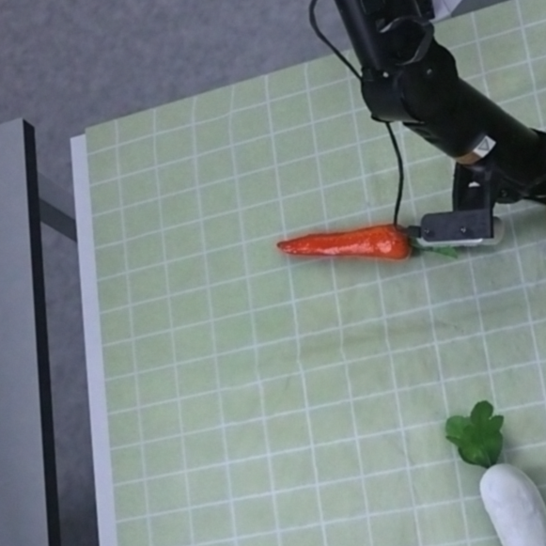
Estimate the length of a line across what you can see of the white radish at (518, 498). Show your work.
Real size ≈ 4.8 cm
Opposite edges: (488, 513), (537, 489)
Size in the image = sqrt((537 - 488)^2 + (513 - 489)^2) = 55 px
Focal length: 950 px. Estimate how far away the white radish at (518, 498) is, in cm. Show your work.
Depth = focal length * real size / size in the image = 950 * 4.8 / 55 = 82.9 cm
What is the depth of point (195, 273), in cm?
104.2
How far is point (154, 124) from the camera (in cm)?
109.5
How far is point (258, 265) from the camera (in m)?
1.021
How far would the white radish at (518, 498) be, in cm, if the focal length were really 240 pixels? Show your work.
Depth = focal length * real size / size in the image = 240 * 4.8 / 55 = 20.9 cm
